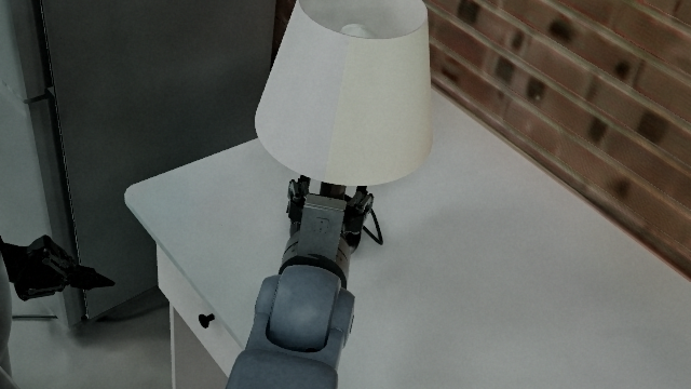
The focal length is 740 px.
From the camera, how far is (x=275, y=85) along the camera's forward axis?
85.9 cm

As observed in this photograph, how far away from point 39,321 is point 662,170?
141.7cm

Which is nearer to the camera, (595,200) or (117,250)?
(595,200)

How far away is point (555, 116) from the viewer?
121.1 cm

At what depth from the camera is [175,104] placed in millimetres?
1543

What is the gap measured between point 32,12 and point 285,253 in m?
0.699

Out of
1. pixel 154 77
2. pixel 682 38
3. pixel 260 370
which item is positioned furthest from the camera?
pixel 154 77

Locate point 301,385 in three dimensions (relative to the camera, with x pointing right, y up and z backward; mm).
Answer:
(-38, -166, -650)

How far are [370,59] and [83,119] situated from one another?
2.650ft

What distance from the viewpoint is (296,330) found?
0.705 metres

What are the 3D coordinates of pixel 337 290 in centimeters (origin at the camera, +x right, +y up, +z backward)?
(-0.8, -9.3, -72.7)

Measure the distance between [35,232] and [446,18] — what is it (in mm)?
964

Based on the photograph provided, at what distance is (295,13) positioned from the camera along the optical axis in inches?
32.23

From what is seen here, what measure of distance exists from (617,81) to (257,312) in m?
0.683

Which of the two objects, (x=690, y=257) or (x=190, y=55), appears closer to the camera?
(x=690, y=257)

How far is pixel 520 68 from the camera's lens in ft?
4.031

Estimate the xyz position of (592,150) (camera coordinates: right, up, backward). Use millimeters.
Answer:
(393, 70, -1185)

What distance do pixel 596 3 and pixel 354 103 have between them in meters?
0.481

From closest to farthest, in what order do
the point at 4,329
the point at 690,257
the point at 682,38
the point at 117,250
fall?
the point at 4,329, the point at 682,38, the point at 690,257, the point at 117,250

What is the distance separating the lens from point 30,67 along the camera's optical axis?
4.135 ft

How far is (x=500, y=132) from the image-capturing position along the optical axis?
131.5 cm

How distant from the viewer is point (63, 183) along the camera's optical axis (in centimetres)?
147.1

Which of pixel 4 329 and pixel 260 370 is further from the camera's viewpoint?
pixel 260 370
